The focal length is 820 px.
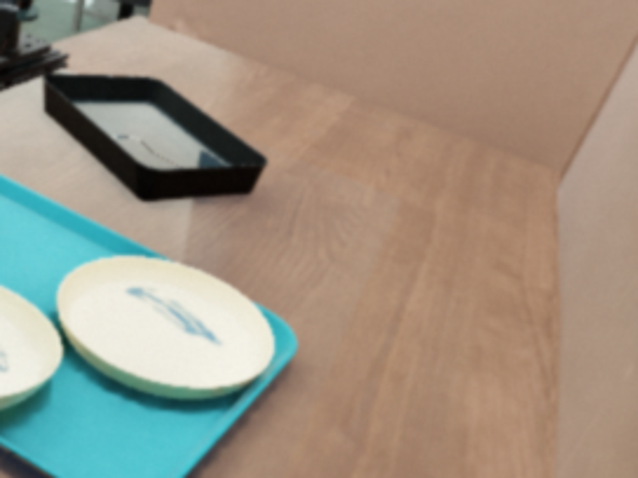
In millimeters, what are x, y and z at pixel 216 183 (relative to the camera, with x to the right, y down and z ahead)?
(-120, -61, 953)

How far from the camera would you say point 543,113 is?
148.5 cm

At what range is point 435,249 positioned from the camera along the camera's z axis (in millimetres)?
1045

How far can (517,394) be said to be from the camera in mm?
801

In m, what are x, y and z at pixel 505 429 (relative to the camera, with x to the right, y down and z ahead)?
(0.160, 0.170, 0.740)

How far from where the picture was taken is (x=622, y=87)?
1280 mm

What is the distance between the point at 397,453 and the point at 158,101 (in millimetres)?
663

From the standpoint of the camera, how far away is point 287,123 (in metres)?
1.29

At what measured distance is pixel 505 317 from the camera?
0.94 meters

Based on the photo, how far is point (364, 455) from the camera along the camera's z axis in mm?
639

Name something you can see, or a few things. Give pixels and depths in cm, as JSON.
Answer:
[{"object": "pale yellow plate", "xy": [158, 350], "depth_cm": 65.0}, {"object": "black tray", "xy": [123, 123], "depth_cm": 105.1}]

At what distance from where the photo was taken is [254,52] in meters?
1.54
